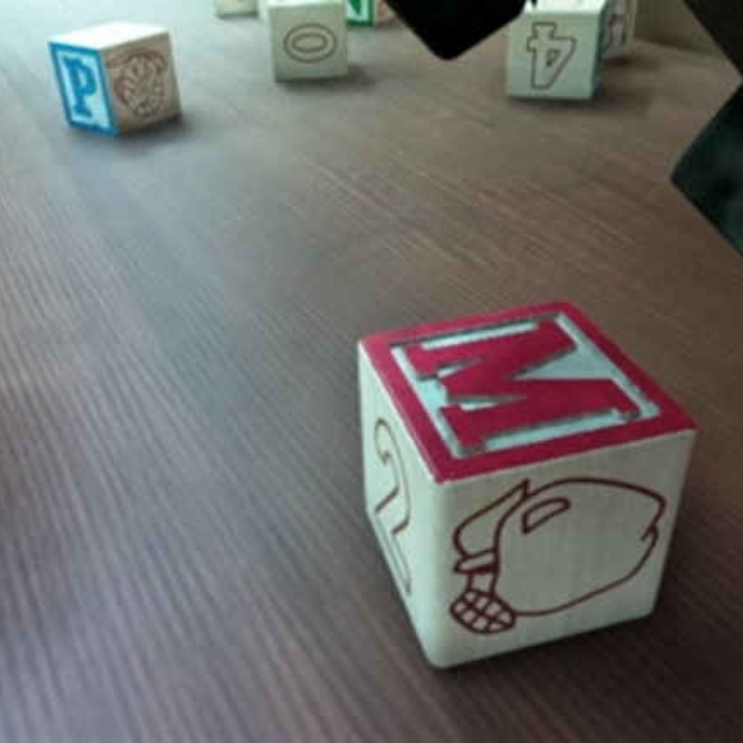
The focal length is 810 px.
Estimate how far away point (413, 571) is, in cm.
9.6
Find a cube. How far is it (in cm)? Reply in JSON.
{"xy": [504, 439], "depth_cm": 8.6}
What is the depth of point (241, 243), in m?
0.20
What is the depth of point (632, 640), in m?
0.10
